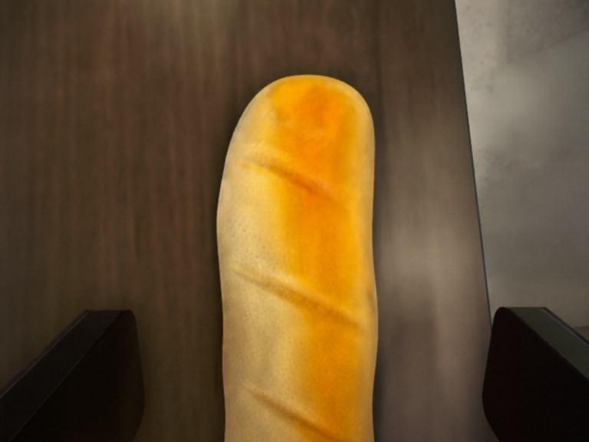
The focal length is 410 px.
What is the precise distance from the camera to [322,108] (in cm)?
7.8

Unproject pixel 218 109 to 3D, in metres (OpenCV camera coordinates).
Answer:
(-0.018, -0.027, 0.099)

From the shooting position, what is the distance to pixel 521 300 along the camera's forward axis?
805mm

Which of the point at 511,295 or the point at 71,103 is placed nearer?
the point at 71,103

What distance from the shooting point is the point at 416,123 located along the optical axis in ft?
0.325

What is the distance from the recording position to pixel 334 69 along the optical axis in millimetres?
100

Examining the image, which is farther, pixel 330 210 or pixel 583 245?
pixel 583 245

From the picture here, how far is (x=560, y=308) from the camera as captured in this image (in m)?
0.805

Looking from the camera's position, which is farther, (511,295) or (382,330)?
(511,295)

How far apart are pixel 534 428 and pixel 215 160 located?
0.080 metres

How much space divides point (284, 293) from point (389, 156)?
4.6cm

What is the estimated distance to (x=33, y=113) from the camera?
0.324ft

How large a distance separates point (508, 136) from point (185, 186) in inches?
35.10

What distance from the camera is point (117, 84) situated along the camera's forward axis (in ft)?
0.327

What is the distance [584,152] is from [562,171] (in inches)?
2.46

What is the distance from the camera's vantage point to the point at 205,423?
0.092 m

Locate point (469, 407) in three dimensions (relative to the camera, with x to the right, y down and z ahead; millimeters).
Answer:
(40, 43, 92)

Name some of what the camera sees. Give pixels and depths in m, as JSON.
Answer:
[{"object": "yellow toy bread", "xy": [294, 212], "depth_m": 0.073}]
